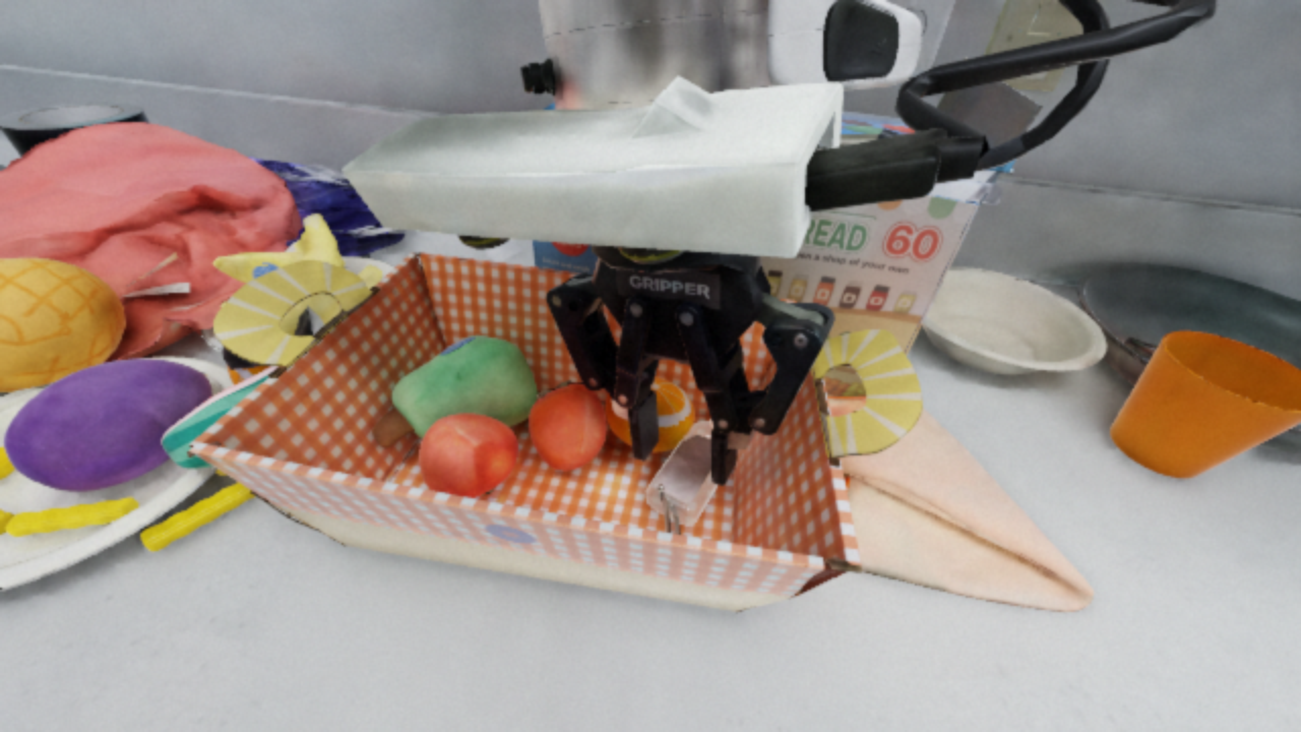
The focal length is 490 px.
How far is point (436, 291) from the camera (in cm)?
33.9
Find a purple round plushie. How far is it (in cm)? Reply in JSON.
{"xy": [74, 419], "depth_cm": 26.2}
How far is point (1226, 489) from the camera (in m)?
0.339
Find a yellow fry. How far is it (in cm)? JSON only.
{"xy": [23, 519], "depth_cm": 26.5}
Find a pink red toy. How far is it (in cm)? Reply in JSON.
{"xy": [468, 458], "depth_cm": 25.6}
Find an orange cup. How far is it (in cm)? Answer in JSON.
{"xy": [1180, 401], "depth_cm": 31.4}
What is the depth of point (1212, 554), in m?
0.300
